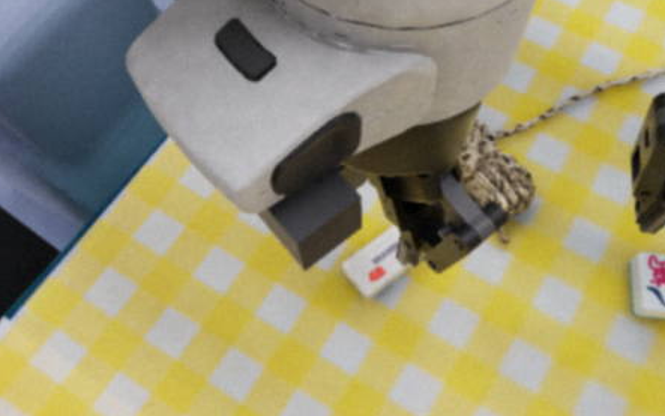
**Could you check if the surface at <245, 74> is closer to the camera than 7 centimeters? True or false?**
False.

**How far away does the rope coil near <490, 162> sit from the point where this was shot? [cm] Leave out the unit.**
41.9

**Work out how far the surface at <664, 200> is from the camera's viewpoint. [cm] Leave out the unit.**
29.9

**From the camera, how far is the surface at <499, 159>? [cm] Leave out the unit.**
41.9

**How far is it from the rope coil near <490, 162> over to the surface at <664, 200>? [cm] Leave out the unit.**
13.7

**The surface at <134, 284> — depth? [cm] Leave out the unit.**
43.2

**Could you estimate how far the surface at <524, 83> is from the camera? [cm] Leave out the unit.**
49.4

